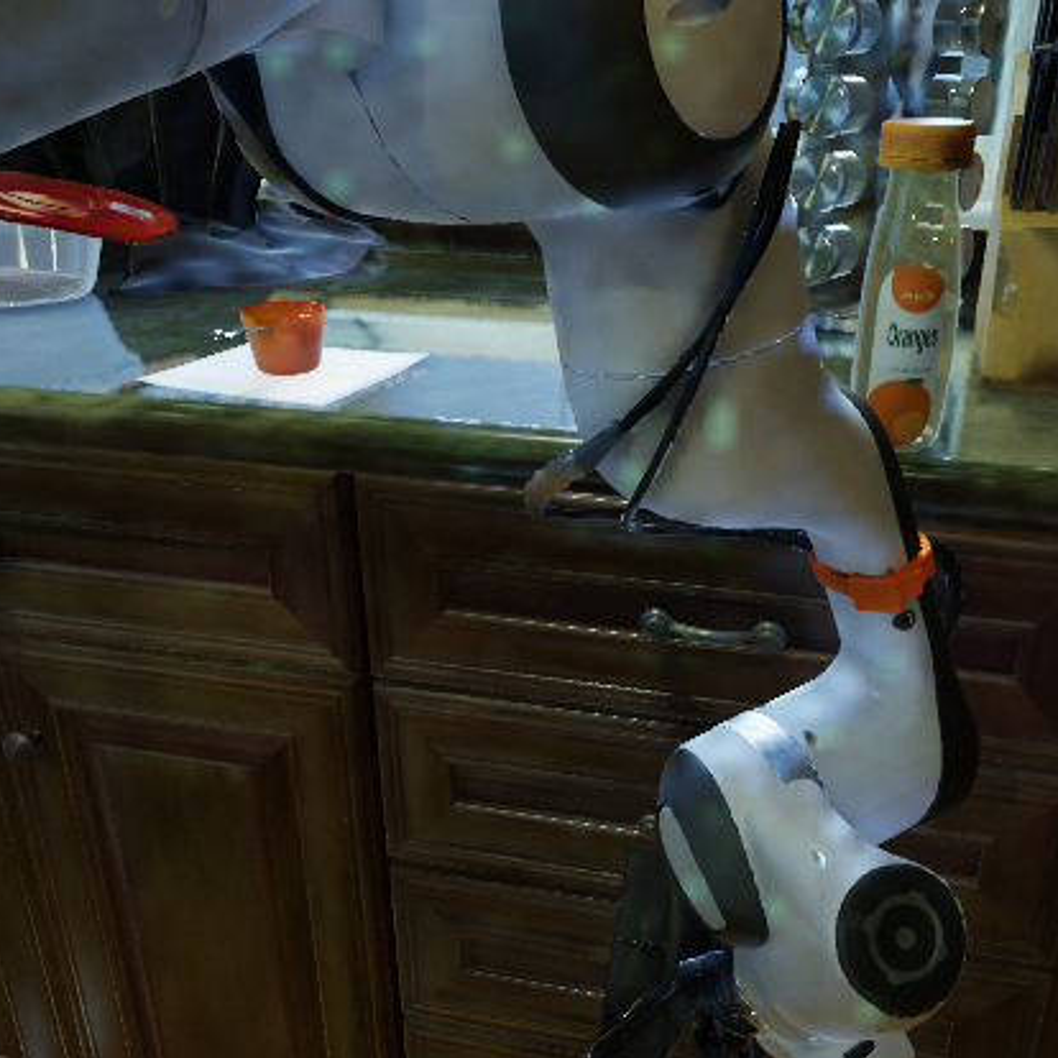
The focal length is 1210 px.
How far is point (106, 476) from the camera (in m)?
0.884
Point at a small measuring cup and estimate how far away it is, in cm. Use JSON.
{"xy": [292, 343], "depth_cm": 87.3}
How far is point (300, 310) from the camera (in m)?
0.913
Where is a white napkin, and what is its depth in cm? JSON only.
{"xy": [221, 374], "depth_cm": 89.8}
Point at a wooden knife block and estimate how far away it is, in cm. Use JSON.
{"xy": [1051, 254], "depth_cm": 83.3}
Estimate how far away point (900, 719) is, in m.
0.629
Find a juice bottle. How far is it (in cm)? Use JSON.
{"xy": [921, 259], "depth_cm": 69.3}
